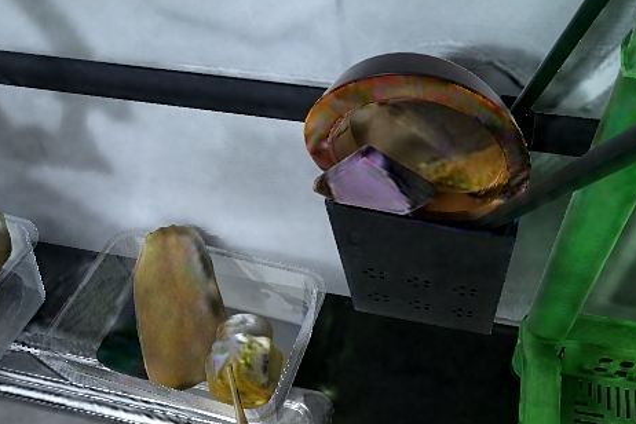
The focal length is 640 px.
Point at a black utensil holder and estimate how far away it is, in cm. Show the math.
Location: (383, 280)
Edge pixels: (340, 259), (506, 276)
Span in pixels = √((506 - 340)² + (276 - 259)²) = 167 px
True span ≈ 7.9 cm
Depth = focal length × true span / span in pixels = 640 × 7.9 / 167 = 30.3 cm
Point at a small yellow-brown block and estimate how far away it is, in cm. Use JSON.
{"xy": [244, 379], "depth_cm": 38.0}
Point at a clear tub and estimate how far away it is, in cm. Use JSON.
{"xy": [101, 303], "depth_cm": 45.5}
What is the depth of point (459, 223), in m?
0.333
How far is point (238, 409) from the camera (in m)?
0.372
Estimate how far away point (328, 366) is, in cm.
46.0
